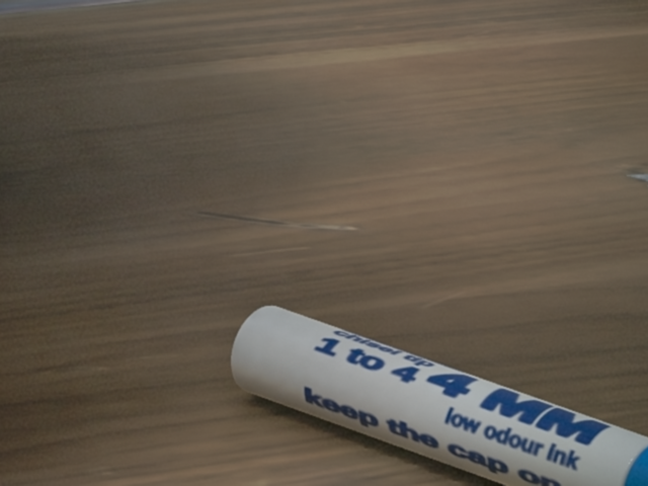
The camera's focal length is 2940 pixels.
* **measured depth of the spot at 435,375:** 21.6 inches
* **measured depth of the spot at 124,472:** 21.5 inches
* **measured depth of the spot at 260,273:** 25.5 inches
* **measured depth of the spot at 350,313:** 24.6 inches
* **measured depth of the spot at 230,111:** 29.9 inches
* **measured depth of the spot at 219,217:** 26.8 inches
